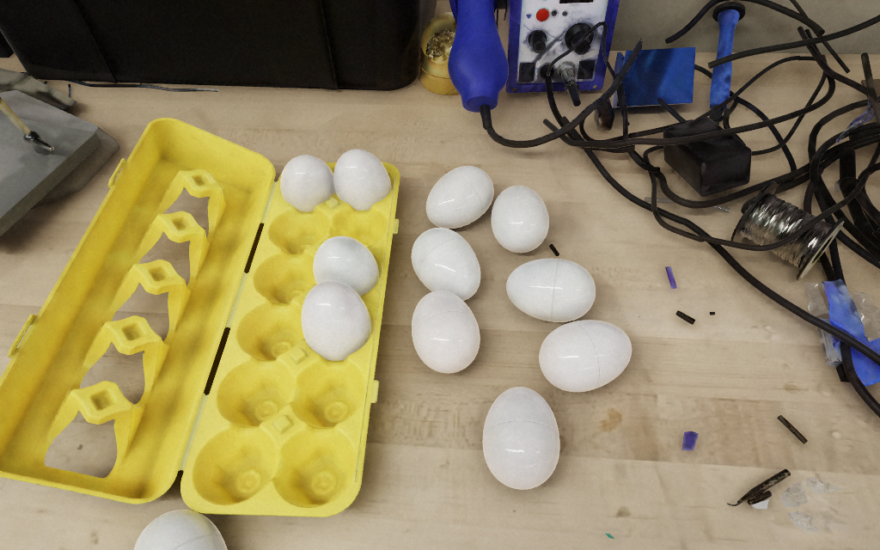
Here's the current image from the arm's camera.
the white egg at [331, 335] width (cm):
4.5
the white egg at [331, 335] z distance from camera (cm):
37.8
